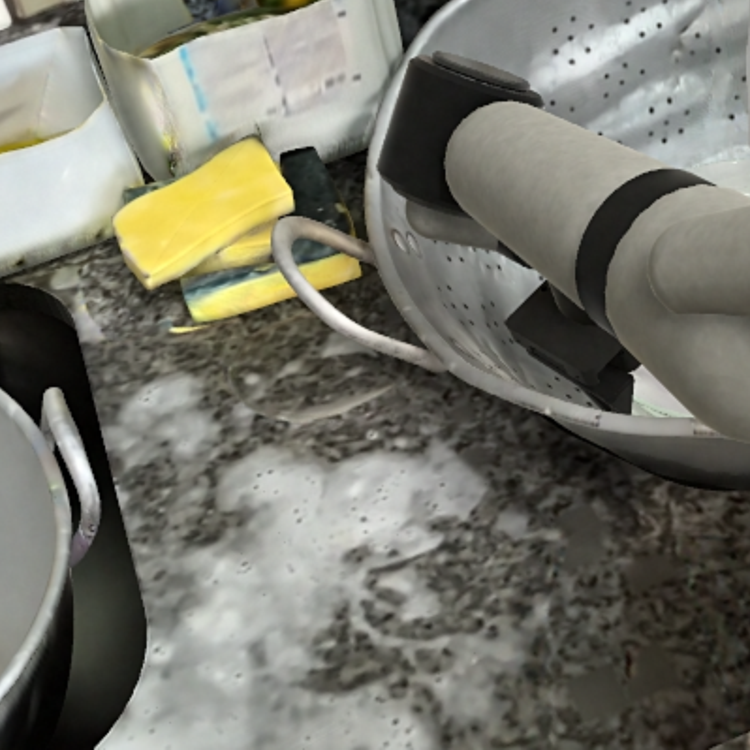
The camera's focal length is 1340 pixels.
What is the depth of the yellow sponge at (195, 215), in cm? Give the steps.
Real size ≈ 10.5 cm
Opposite edges: (124, 256), (276, 169)
Size in pixels = √((276 - 124)² + (256 - 169)²) = 175 px
Depth = focal length · real size / size in pixels = 1340 · 10.5 / 175 = 80.4 cm
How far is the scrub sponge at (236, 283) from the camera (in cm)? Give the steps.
Real size ≈ 2.7 cm
Opposite edges: (233, 267), (242, 311)
Size in pixels = √((242 - 233)² + (311 - 267)²) = 45 px
Depth = focal length · real size / size in pixels = 1340 · 2.7 / 45 = 80.4 cm
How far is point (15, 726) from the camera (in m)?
0.69
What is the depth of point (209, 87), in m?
0.81
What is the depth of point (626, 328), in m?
0.44
